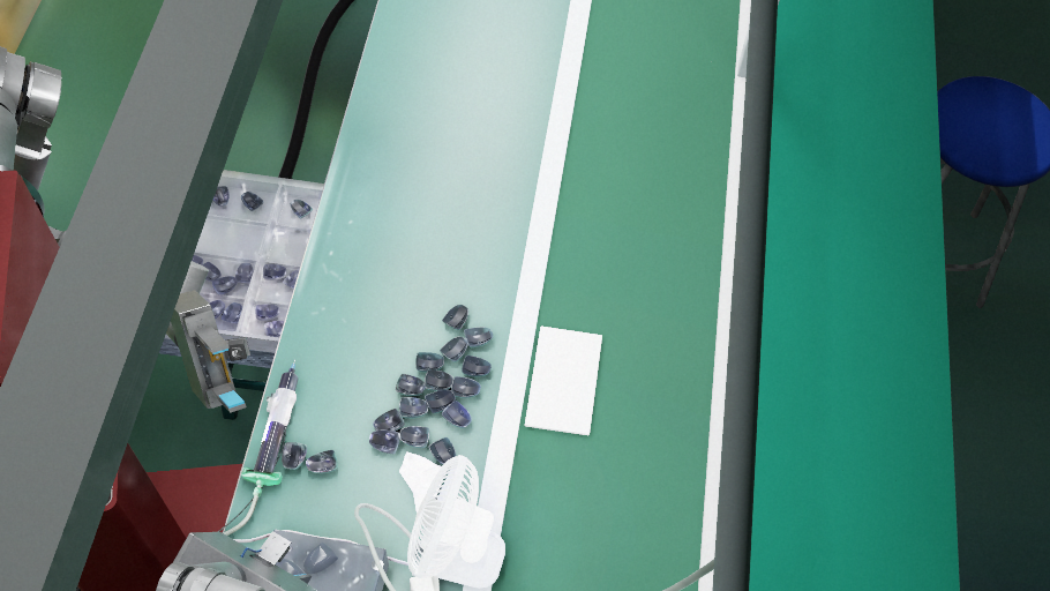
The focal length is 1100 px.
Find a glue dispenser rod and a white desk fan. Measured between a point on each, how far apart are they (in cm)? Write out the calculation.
Glue dispenser rod: pixel (269, 442), depth ≈ 163.4 cm
White desk fan: pixel (481, 551), depth ≈ 155.1 cm
Offset across the image ≈ 35.8 cm
Depth offset = 163.4 − 155.1 = 8.3 cm
Distance = √(offset across the image² + depth offset²) = √(35.8² + 8.3²) = 36.7 cm
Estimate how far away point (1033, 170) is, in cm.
245.9
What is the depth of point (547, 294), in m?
1.841
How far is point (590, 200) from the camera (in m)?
1.941
